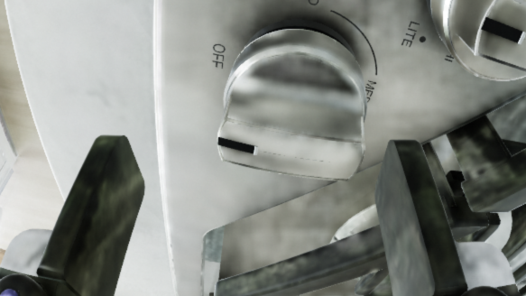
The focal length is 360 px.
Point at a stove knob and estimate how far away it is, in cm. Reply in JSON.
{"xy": [277, 110], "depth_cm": 9.1}
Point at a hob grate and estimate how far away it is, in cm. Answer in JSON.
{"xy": [336, 268], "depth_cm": 14.3}
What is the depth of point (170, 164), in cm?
15.7
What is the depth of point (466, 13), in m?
0.070
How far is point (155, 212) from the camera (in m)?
0.195
